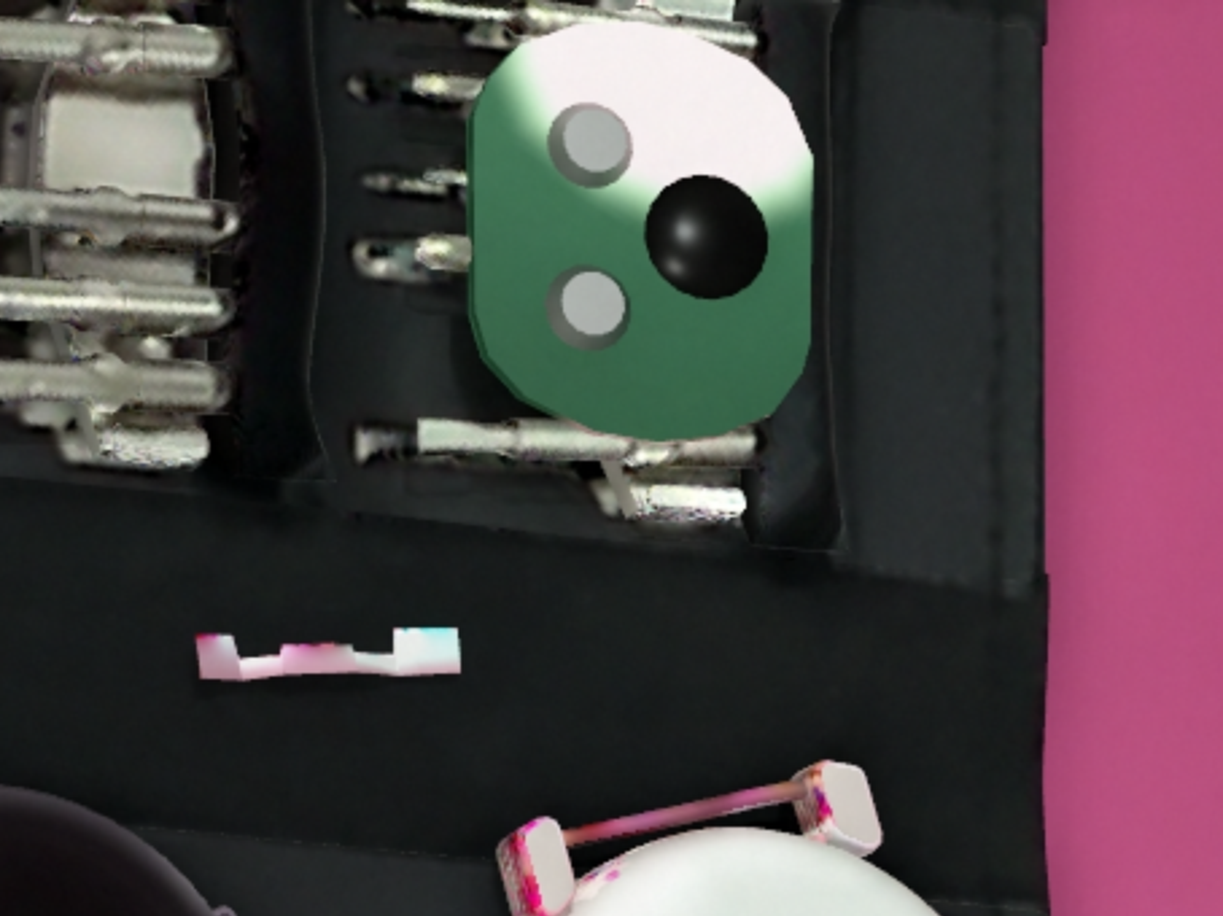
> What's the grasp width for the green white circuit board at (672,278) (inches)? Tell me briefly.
Somewhere near 1.0 inches.
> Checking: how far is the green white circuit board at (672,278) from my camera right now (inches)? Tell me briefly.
Close to 19.2 inches.
